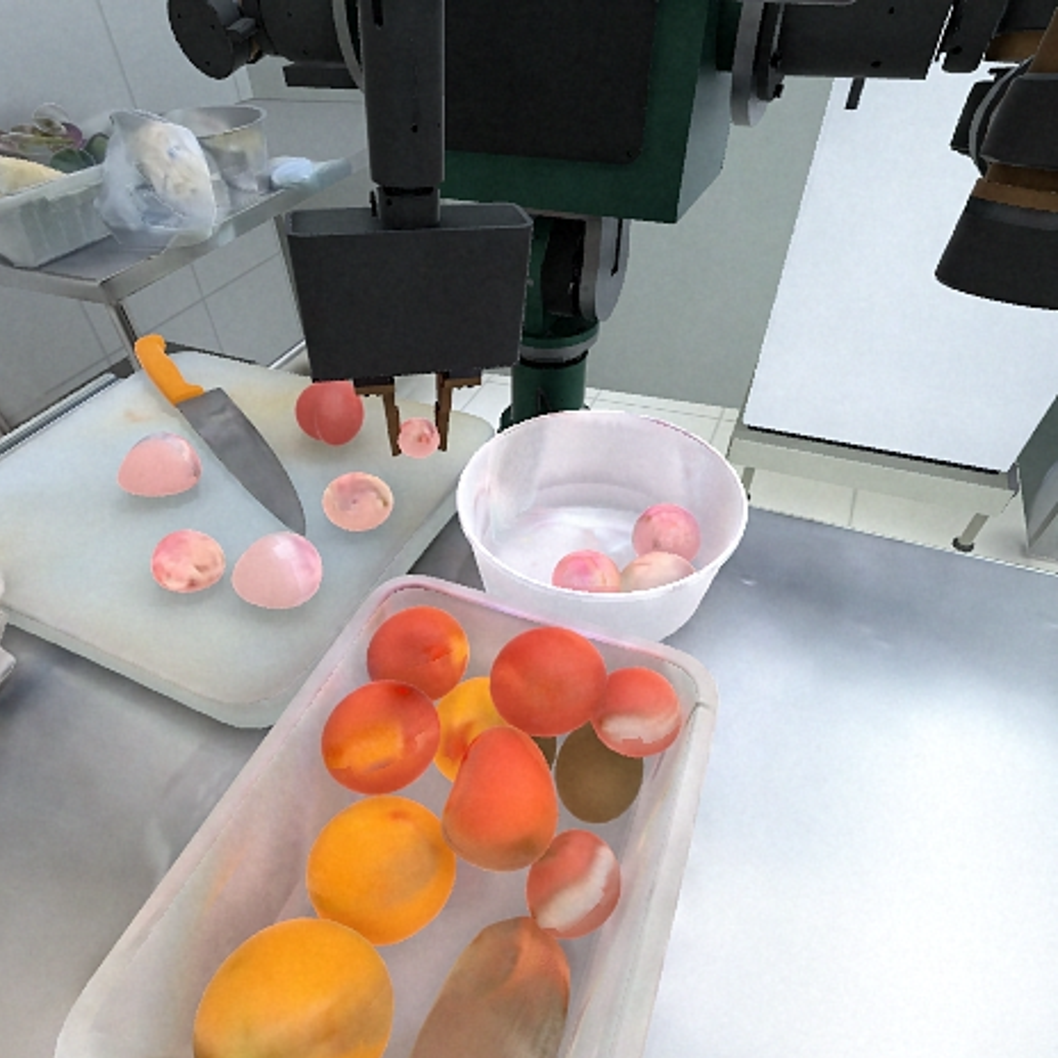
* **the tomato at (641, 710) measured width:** 39 millimetres
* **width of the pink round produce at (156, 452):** 58 millimetres
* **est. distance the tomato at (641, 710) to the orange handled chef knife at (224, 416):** 478 millimetres
